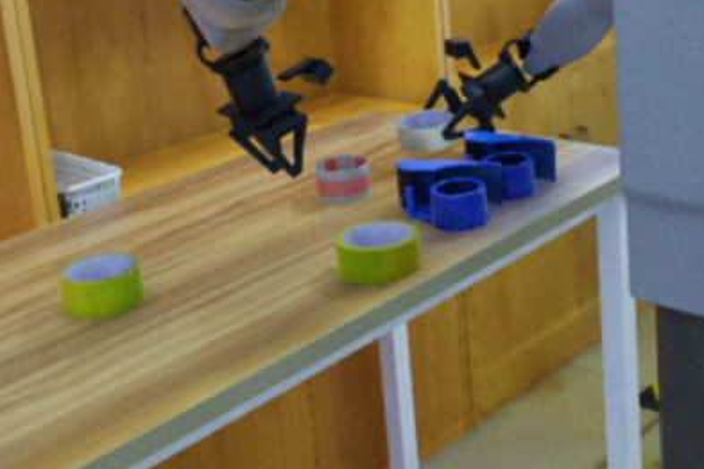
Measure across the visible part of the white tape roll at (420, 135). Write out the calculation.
Real span ≈ 7.3 cm
Edges: (397, 135), (443, 128)
Span in pixels = √((443 − 397)² + (135 − 128)²) = 47 px
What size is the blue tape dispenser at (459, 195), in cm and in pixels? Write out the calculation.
Real span ≈ 13.8 cm
Edges: (399, 195), (501, 195)
Span in pixels = 501 − 399 = 102 px
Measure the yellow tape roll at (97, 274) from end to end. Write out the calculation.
Real span ≈ 9.0 cm
Edges: (61, 292), (141, 278)
Span in pixels = √((141 − 61)² + (292 − 278)²) = 81 px
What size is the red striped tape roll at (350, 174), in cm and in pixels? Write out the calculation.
Real span ≈ 7.7 cm
Edges: (315, 181), (368, 176)
Span in pixels = √((368 − 315)² + (181 − 176)²) = 53 px
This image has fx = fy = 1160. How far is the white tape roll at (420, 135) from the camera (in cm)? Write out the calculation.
Distance from the camera = focal length × real span / span in pixels = 1160 × 7.3 / 47 = 180.2 cm
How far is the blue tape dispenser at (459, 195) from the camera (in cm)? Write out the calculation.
Distance from the camera = focal length × real span / span in pixels = 1160 × 13.8 / 102 = 156.9 cm
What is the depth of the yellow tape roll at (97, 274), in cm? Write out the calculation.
Distance from the camera = focal length × real span / span in pixels = 1160 × 9.0 / 81 = 128.9 cm
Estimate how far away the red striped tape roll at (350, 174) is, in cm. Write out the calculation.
Distance from the camera = focal length × real span / span in pixels = 1160 × 7.7 / 53 = 168.5 cm
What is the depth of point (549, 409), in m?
2.503
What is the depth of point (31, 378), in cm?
118.6
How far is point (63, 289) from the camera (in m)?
1.325
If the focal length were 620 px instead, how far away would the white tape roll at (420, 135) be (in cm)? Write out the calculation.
Distance from the camera = focal length × real span / span in pixels = 620 × 7.3 / 47 = 96.3 cm
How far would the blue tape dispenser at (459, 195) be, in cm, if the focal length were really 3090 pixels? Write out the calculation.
Distance from the camera = focal length × real span / span in pixels = 3090 × 13.8 / 102 = 418.1 cm
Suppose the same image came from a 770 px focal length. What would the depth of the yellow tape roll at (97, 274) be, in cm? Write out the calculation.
Distance from the camera = focal length × real span / span in pixels = 770 × 9.0 / 81 = 85.6 cm
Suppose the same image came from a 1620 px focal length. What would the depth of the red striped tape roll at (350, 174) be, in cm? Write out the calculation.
Distance from the camera = focal length × real span / span in pixels = 1620 × 7.7 / 53 = 235.4 cm
